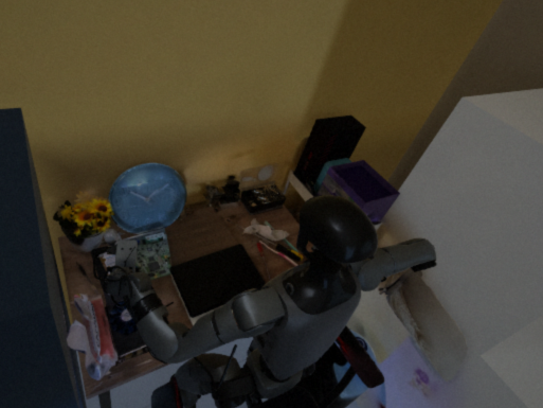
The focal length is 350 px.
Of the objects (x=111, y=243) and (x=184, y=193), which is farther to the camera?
(x=184, y=193)

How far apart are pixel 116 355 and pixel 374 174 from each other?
1.014 m

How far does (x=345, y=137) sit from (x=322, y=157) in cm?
10.9

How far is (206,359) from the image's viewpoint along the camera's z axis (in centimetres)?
101.1

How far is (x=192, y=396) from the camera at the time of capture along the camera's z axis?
1160 millimetres

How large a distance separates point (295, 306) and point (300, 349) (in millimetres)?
120

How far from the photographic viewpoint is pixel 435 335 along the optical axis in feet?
3.934

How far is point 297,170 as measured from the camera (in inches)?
55.63

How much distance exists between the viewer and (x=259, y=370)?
93.5cm

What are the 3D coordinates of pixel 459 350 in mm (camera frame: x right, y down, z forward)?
(569, 442, 1165)

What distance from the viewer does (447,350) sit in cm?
119.3

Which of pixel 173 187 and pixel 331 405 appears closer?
pixel 173 187

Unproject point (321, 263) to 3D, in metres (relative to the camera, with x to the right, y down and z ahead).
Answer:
(0.094, 0.113, 0.692)

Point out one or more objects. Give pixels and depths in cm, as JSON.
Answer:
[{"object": "light blue clock", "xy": [158, 206], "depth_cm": 111.6}, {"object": "black screw bit tray", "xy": [260, 179], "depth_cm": 137.2}, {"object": "yellow sunflowers", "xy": [98, 210], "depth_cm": 95.3}]

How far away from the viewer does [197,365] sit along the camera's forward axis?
1.014 meters

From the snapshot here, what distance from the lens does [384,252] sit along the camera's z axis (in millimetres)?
841

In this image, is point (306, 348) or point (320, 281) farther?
point (306, 348)

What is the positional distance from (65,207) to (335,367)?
1.124 meters
